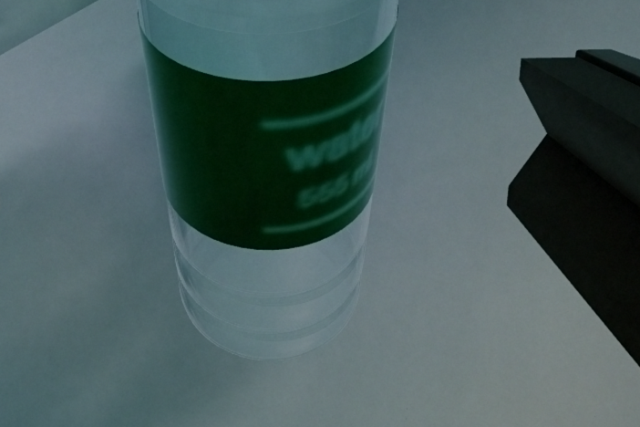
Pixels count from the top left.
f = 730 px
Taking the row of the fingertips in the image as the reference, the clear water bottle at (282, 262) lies below it.
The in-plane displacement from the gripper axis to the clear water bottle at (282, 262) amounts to 1 cm to the right and 6 cm down.
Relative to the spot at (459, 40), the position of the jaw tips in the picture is lower.
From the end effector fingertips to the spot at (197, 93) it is 5 cm.
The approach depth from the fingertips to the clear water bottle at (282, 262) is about 7 cm.
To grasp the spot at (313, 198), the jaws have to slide right.
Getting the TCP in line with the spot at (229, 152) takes 1 cm to the left and 2 cm down.
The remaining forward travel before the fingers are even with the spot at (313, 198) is 6 cm.
